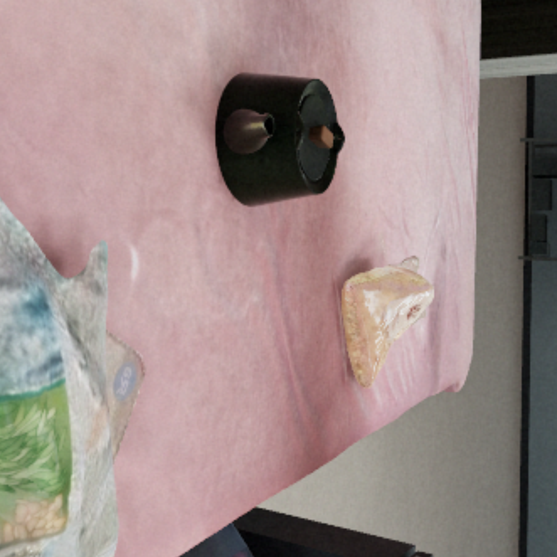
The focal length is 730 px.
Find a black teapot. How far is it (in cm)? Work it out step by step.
Position in the image: (243, 137)
Opposite edges: (280, 76), (280, 201)
Size in the image = 201 - 76 = 125 px
Real size ≈ 8.6 cm
Depth = focal length × real size / size in the image = 730 × 8.6 / 125 = 50.2 cm
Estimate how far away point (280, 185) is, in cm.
49.0
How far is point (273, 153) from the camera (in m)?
0.48
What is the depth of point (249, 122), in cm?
45.7
